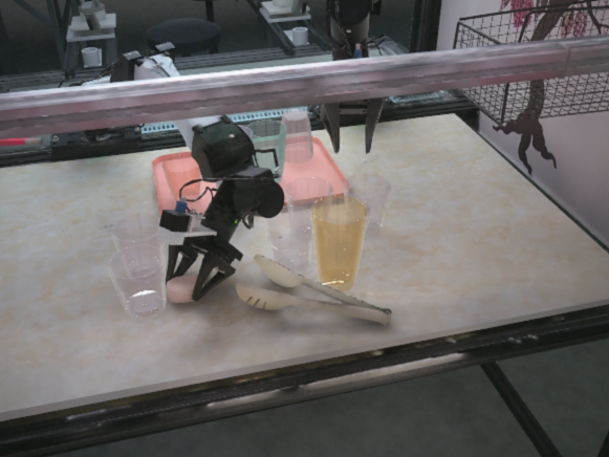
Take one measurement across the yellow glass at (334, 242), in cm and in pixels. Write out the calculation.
True size ≈ 7.5 cm
Endpoints: (313, 239), (362, 246)
Size in the image = √((362 - 313)² + (246 - 239)²) = 49 px
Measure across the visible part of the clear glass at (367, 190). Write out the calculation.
True size ≈ 9.4 cm
Endpoints: (359, 174), (382, 220)
Size in the image = √((382 - 359)² + (220 - 174)²) = 51 px
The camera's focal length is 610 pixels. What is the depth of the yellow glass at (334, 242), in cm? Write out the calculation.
Depth = focal length · true size / size in the image = 610 · 7.5 / 49 = 93.4 cm
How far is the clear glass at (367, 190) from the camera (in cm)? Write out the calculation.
Depth = focal length · true size / size in the image = 610 · 9.4 / 51 = 112.4 cm
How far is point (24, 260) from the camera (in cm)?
105.6
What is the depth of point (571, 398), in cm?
172.9
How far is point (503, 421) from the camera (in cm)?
167.1
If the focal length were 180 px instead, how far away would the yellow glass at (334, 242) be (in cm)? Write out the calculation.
Depth = focal length · true size / size in the image = 180 · 7.5 / 49 = 27.6 cm
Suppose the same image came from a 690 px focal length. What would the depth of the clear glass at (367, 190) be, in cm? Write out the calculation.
Depth = focal length · true size / size in the image = 690 · 9.4 / 51 = 127.2 cm
